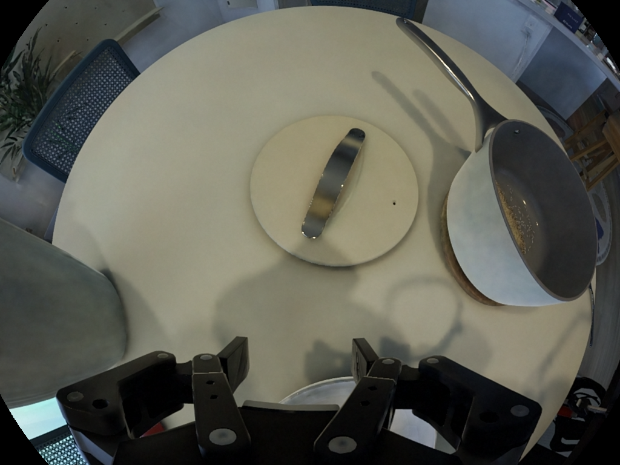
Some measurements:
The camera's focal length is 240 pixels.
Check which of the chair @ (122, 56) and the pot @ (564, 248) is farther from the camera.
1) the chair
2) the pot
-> 1)
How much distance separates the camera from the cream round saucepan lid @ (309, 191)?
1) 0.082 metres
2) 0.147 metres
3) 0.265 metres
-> 3)
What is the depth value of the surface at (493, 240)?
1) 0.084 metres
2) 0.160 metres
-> 2)
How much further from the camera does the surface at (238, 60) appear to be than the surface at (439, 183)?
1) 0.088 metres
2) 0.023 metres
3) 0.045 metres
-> 1)
